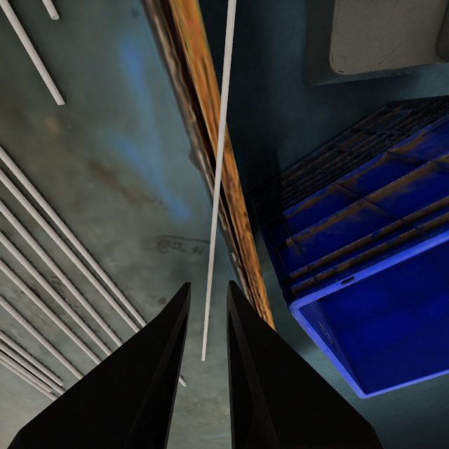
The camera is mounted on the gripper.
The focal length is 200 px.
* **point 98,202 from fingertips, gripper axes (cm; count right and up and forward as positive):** (-5.1, 4.8, 0.8)
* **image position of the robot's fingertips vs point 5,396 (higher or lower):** higher
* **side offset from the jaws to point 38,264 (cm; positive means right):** -9.4
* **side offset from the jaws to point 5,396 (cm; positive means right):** -18.1
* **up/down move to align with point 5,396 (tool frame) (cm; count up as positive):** -12.9
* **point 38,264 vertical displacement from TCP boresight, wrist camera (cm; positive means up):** 1.2
